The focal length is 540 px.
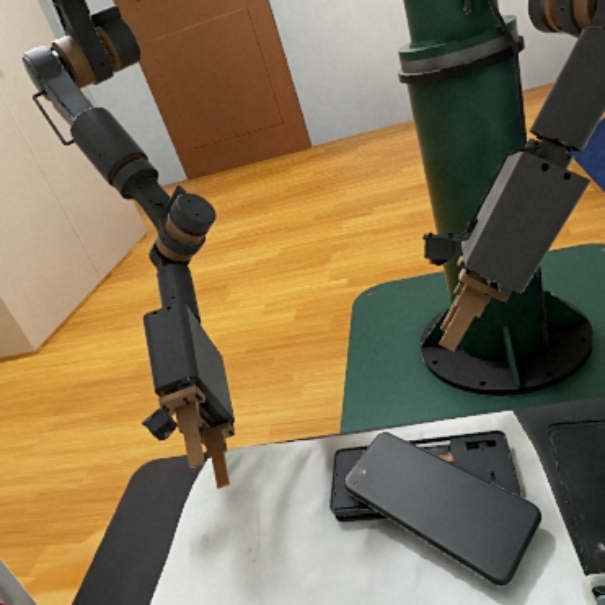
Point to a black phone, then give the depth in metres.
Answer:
(486, 545), 0.450 metres

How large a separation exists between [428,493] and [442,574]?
0.07 m

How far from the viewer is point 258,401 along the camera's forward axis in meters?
1.29

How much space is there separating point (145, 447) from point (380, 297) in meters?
0.67

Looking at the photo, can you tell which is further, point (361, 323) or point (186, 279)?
point (361, 323)

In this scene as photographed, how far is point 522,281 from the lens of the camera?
373 mm

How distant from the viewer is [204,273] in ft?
6.77

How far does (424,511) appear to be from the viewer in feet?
1.61

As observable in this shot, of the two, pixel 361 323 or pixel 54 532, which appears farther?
pixel 54 532

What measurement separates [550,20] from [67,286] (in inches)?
79.28

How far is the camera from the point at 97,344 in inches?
71.40

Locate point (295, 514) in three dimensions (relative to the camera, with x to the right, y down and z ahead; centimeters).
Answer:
(-0.7, 21.9, 56.1)

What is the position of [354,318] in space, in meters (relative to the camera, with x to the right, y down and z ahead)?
(0.098, 0.030, 1.008)

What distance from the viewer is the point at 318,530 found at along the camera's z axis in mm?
537

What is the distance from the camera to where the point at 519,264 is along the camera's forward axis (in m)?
0.37

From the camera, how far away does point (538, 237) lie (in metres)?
0.36

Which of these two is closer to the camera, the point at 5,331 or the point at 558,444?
the point at 558,444

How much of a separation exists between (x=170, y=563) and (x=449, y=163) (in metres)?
0.54
